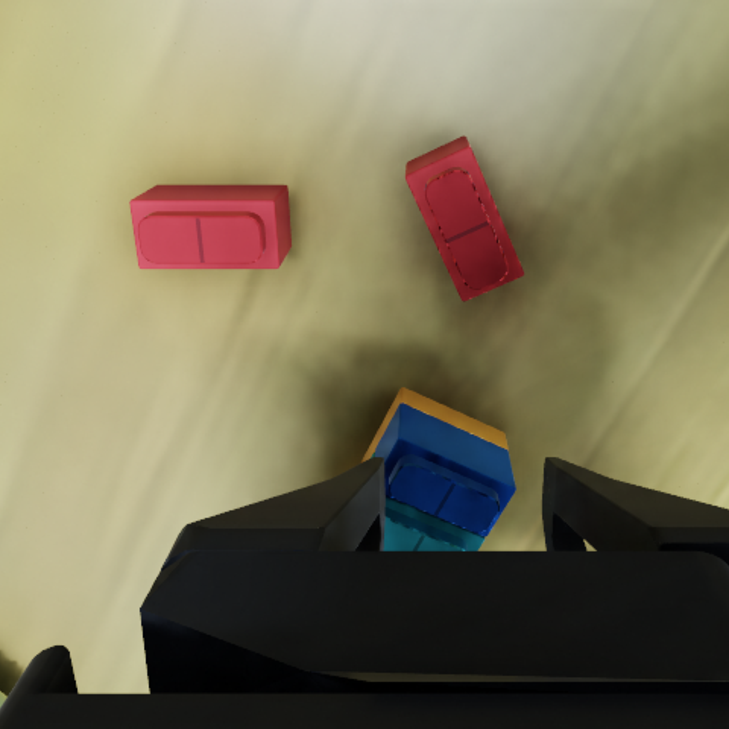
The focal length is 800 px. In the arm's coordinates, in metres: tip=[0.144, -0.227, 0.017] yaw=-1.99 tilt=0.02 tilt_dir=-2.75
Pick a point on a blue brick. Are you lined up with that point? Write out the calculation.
Blue brick: pixel (432, 471)
Spot straight below the gripper: (456, 408)
Gap right in the image ≈ -0.008 m
Gap up in the image ≈ 0.000 m
Image right, in the arm's axes = (cos(yaw), sin(yaw)) = (cos(-1.99), sin(-1.99)) = (-0.407, -0.913)
Image up, in the arm's axes = (-sin(yaw), cos(yaw)) = (0.913, -0.407)
Move = gap right × image right + gap up × image up = -0.008 × (-0.407, -0.913) + 0.000 × (0.913, -0.407) = (0.003, 0.007) m
Goal = tip + move = (0.144, -0.227) + (0.003, 0.007) = (0.147, -0.220) m
Distance to move = √(0.003² + 0.007²) = 0.008 m
Lined up (within 0.02 m)? 0.008 < 0.02, so yes
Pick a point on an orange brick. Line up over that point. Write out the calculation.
Orange brick: pixel (429, 407)
Spot straight below the gripper: (456, 408)
Gap right in the image ≈ -0.008 m
Gap up in the image ≈ 0.003 m
Image right, in the arm's axes = (cos(yaw), sin(yaw)) = (cos(-1.99), sin(-1.99)) = (-0.407, -0.913)
Image up, in the arm's axes = (-sin(yaw), cos(yaw)) = (0.913, -0.407)
Move = gap right × image right + gap up × image up = -0.008 × (-0.407, -0.913) + 0.003 × (0.913, -0.407) = (0.006, 0.006) m
Goal = tip + move = (0.144, -0.227) + (0.006, 0.006) = (0.150, -0.221) m
Distance to move = √(0.006² + 0.006²) = 0.008 m
Lined up to begin with (within 0.02 m)? 0.008 < 0.02, so yes
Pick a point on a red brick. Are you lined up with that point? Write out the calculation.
Red brick: pixel (457, 175)
Spot straight below the gripper: (456, 408)
Gap right in the image ≈ -0.002 m
Gap up in the image ≈ 0.066 m
Image right, in the arm's axes = (cos(yaw), sin(yaw)) = (cos(-1.99), sin(-1.99)) = (-0.407, -0.913)
Image up, in the arm's axes = (-sin(yaw), cos(yaw)) = (0.913, -0.407)
Move = gap right × image right + gap up × image up = -0.002 × (-0.407, -0.913) + 0.066 × (0.913, -0.407) = (0.061, -0.025) m
Goal = tip + move = (0.144, -0.227) + (0.061, -0.025) = (0.205, -0.252) m
Distance to move = √(0.061² + (-0.025)²) = 0.066 m
Lined up (within 0.02 m)? 0.066 ≥ 0.02, so no
